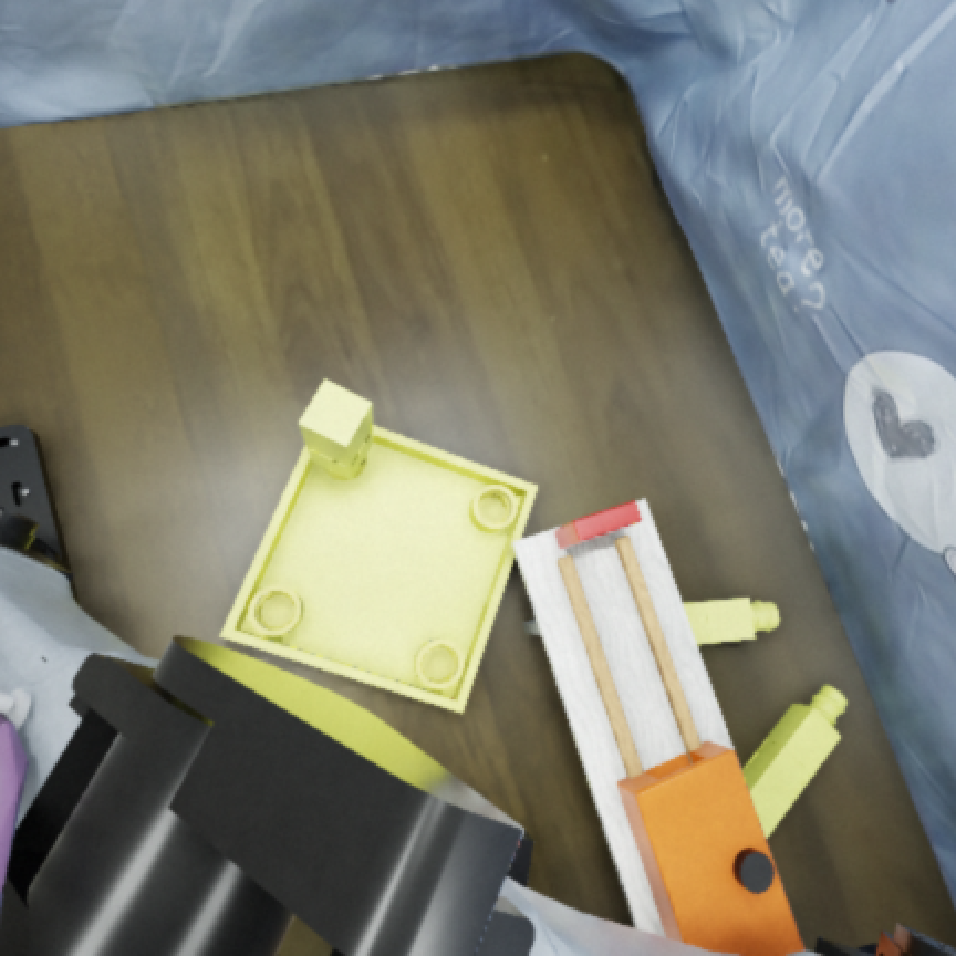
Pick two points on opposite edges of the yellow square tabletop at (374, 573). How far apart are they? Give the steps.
Physical size ≈ 16.1 cm
Edge pixels: (341, 674), (418, 442)
Size in pixels = √((418 − 341)² + (674 − 442)²) = 244 px
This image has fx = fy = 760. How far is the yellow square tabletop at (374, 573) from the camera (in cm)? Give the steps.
Depth = focal length × physical size ÷ size in pixels = 760 × 16.1 ÷ 244 = 50.1 cm
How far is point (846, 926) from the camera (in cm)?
56.1
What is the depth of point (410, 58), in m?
0.62
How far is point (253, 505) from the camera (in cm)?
53.0
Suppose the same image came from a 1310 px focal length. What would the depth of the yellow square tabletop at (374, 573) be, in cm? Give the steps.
Depth = focal length × physical size ÷ size in pixels = 1310 × 16.1 ÷ 244 = 86.4 cm
